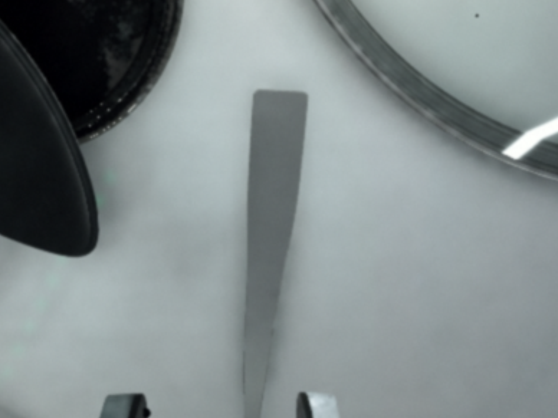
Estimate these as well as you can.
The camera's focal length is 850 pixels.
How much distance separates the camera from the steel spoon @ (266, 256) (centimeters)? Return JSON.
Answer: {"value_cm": 25.7}
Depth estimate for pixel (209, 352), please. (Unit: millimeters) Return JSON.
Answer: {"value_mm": 276}
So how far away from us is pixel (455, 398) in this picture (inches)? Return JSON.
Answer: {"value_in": 11.2}
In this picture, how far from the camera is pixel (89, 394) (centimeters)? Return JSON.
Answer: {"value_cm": 28.1}
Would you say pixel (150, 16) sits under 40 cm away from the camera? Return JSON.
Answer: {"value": true}
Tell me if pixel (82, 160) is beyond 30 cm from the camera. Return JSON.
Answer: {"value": false}
